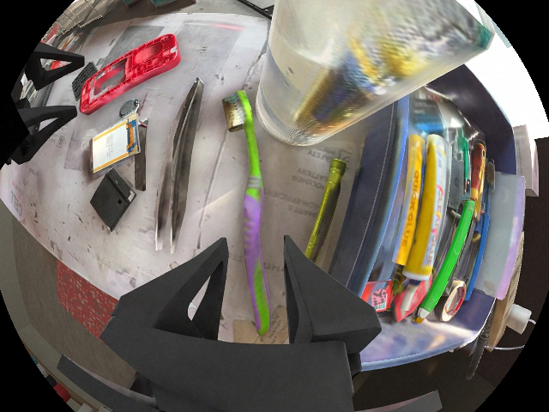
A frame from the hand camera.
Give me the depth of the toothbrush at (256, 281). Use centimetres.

Estimated at 13.6 cm.

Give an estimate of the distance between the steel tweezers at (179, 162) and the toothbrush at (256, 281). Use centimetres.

That's roughly 10.4 cm.

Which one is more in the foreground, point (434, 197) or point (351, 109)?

That would be point (351, 109).

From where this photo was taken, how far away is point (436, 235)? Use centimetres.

Approximately 12.3 cm.

